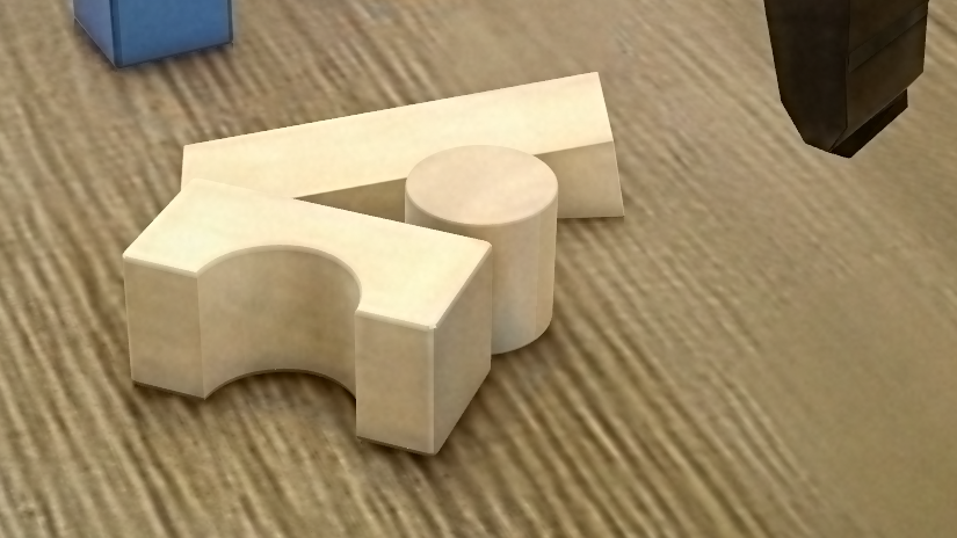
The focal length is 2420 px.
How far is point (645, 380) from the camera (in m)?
0.45
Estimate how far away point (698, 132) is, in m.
0.53
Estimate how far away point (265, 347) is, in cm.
44.7
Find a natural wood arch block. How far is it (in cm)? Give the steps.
Position in the image: (417, 319)
Opposite edges: (124, 275), (490, 356)
Size in the image = sqrt((490 - 124)^2 + (356 - 275)^2) = 375 px
Actual size: about 6.8 cm
Depth = focal length * actual size / size in the image = 2420 * 6.8 / 375 = 43.9 cm
